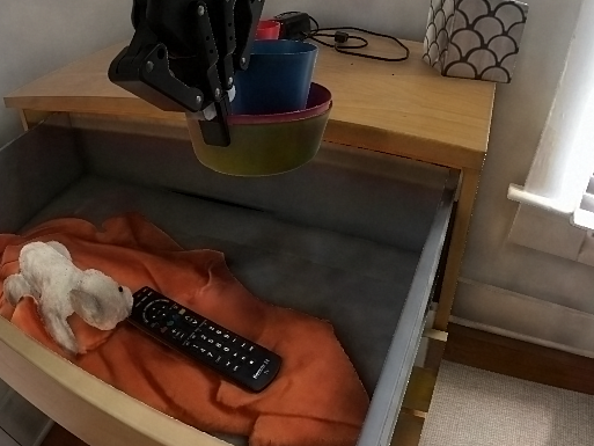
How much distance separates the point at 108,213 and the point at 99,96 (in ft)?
0.776

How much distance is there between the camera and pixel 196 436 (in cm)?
20.2

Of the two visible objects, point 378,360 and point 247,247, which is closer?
point 378,360

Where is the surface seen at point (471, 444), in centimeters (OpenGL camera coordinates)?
(38.5, -51.1, -80.1)

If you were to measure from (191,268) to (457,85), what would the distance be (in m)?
0.432

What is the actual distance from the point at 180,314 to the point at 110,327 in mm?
83

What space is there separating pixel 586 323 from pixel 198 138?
1088mm

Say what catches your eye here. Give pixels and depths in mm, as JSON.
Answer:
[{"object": "green bowl", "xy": [266, 150], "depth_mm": 294}, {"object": "white plush toy", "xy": [101, 297], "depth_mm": 413}, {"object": "patterned tissue box", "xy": [483, 22], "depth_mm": 501}, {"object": "black remote control", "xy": [191, 342], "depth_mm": 429}]

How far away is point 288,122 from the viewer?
0.284m

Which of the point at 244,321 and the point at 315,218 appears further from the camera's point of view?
the point at 315,218

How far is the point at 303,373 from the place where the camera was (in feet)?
1.303

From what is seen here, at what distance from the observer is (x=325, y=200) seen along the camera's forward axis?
0.597 metres

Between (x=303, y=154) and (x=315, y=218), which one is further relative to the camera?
(x=315, y=218)

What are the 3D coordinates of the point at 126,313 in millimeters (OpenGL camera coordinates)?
(-197, -93, -443)

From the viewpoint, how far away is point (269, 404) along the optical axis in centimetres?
37.2

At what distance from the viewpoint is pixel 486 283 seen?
3.346 feet

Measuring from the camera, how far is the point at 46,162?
2.386 feet

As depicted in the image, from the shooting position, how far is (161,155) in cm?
69.4
